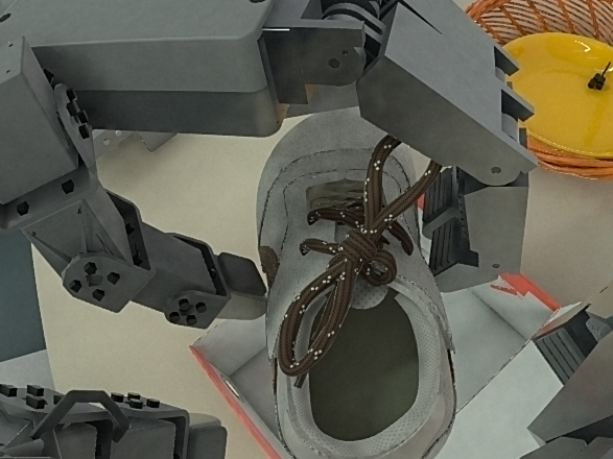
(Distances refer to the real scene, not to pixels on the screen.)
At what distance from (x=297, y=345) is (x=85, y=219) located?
0.250 ft

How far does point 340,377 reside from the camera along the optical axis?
0.202 meters

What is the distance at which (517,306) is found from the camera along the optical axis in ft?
1.237

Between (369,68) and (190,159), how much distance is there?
46.9 centimetres

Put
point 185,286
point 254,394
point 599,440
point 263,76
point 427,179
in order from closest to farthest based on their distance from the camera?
point 599,440, point 263,76, point 427,179, point 185,286, point 254,394

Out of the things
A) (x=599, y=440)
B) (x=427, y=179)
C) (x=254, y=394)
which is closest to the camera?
(x=599, y=440)

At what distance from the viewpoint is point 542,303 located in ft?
1.116

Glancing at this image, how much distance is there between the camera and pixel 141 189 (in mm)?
558

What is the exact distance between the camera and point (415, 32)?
0.414 ft

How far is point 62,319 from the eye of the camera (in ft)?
1.611

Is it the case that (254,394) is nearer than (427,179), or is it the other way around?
(427,179)

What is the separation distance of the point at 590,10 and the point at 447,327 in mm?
547

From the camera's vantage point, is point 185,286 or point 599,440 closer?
point 599,440

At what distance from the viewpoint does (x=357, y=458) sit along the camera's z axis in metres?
0.146

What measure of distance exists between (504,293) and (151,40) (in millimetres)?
338

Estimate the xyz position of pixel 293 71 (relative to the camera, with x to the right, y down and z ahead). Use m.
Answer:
(-0.004, -0.039, 0.127)

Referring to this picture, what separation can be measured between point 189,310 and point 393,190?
0.091 metres

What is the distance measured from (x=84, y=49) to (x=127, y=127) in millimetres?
30

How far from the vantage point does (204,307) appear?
0.600 ft

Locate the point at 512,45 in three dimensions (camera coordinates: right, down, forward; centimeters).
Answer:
(22.7, -20.3, 52.2)

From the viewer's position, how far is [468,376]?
0.395 meters

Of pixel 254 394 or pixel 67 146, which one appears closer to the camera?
pixel 67 146

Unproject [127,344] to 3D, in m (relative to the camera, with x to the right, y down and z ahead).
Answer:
(-0.168, 0.110, 0.466)
